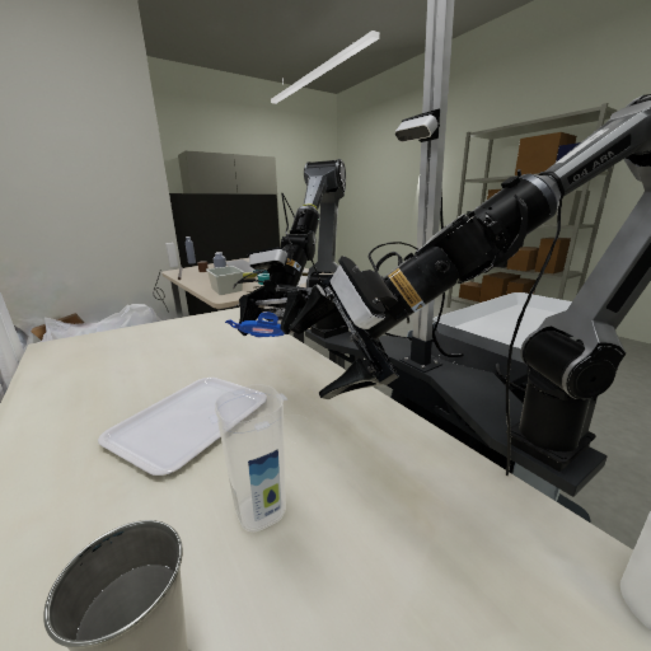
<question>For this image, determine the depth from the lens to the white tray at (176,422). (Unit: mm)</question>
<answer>620 mm.</answer>
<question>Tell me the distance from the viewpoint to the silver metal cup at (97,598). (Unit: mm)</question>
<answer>272 mm.</answer>
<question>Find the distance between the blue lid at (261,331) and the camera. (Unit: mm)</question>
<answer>608 mm.</answer>
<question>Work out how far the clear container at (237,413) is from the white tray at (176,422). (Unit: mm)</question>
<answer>272 mm.</answer>
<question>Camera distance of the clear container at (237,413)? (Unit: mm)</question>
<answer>419 mm.</answer>
